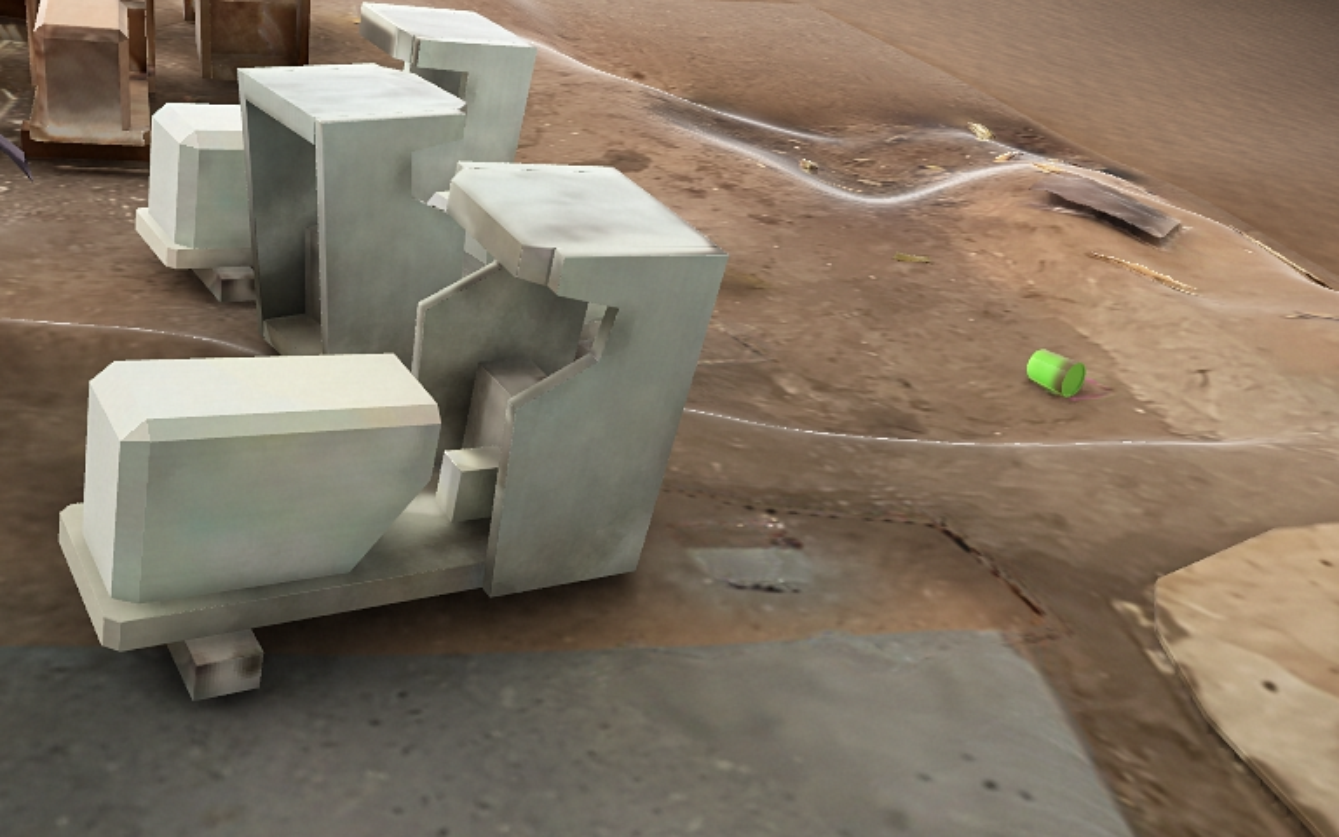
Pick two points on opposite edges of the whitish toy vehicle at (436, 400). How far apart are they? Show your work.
Real size ≈ 28.0 cm
Opposite edges: (59, 517), (711, 315)
Apparent size = √((711 - 59)² + (517 - 315)²) = 683 px
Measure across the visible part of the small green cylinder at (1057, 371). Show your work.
Real size ≈ 4.2 cm
Opposite edges: (1030, 358), (1082, 384)
Apparent size = √((1082 - 1030)² + (384 - 358)²) = 58 px
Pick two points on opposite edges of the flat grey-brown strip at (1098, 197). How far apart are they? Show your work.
Real size ≈ 12.9 cm
Opposite edges: (1043, 177), (1173, 226)
Apparent size = √((1173 - 1043)² + (226 - 177)²) = 139 px
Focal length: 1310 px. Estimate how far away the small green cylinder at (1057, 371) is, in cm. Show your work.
Distance = focal length · real size / apparent size = 1310 · 4.2 / 58 = 94.9 cm
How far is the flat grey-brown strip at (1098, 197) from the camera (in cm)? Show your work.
Distance = focal length · real size / apparent size = 1310 · 12.9 / 139 = 121.6 cm
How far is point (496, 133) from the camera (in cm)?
92.9
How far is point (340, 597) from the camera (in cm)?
53.6
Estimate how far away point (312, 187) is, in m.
0.77
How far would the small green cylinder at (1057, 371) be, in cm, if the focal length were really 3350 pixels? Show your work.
Distance = focal length · real size / apparent size = 3350 · 4.2 / 58 = 242.6 cm
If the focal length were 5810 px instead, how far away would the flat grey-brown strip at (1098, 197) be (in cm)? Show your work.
Distance = focal length · real size / apparent size = 5810 · 12.9 / 139 = 539.2 cm
